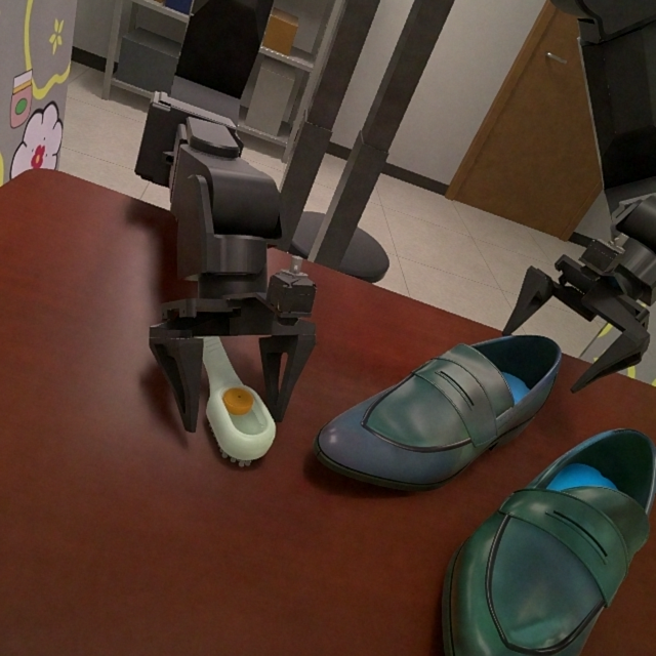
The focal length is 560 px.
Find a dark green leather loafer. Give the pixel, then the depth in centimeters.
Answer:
[493, 378], 52.8 centimeters

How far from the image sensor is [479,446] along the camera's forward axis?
0.508 m

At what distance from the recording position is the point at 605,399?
773 millimetres

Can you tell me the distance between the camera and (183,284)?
621 millimetres

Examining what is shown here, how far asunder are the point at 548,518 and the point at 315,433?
0.674 ft

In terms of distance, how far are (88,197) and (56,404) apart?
1.146ft

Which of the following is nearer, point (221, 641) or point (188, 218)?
point (221, 641)

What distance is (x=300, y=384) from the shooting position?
559mm

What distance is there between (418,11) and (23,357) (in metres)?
0.663

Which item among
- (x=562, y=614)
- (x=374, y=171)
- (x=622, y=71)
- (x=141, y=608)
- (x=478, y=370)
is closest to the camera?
(x=141, y=608)

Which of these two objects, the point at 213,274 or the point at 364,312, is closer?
the point at 213,274

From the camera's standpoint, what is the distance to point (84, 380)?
1.516 feet

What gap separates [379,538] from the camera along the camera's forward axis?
446 millimetres

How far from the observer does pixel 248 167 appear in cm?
47.7

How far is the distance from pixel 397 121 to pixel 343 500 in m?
0.603

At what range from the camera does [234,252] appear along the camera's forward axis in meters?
0.427

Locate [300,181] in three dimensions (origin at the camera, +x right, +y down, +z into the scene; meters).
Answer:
(-0.044, -0.234, 0.899)

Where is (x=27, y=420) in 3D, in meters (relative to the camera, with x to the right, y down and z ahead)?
(-0.221, 0.068, 0.413)
